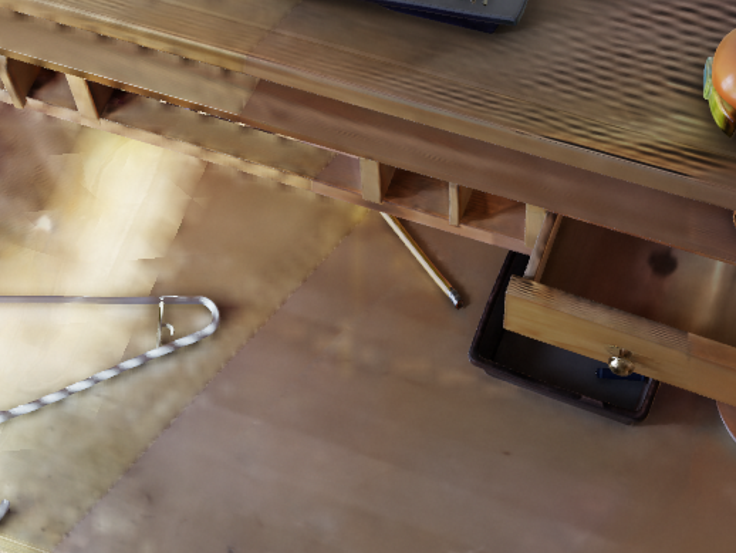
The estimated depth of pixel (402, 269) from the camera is 5.5ft.
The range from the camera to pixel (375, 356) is 5.4ft.
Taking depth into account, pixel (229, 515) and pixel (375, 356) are 0.7ft apart.
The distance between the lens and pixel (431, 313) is 5.4ft.
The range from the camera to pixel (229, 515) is 5.2ft.
